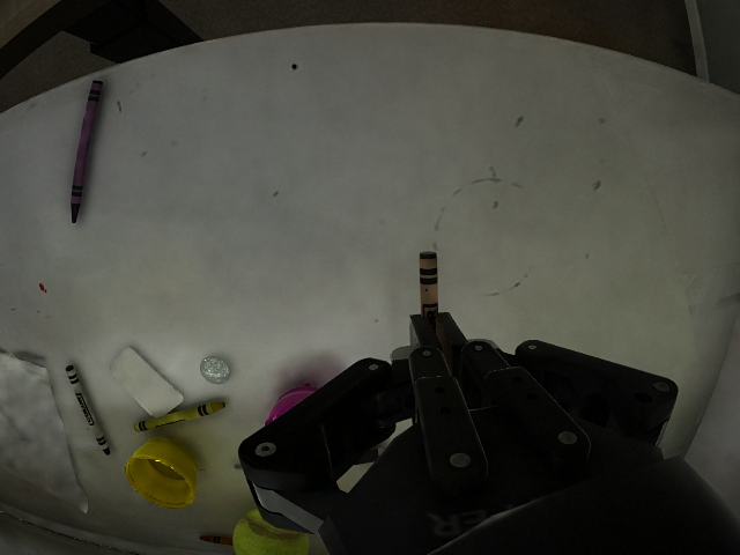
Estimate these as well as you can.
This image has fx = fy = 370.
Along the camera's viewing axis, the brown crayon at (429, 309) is 0.16 meters out.
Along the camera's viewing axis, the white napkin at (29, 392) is 0.22 meters out.
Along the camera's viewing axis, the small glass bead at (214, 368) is 0.22 meters out.
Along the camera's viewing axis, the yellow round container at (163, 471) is 0.25 meters out.
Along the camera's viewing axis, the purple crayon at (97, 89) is 0.17 meters out.
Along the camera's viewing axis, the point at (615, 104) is 0.20 meters out.
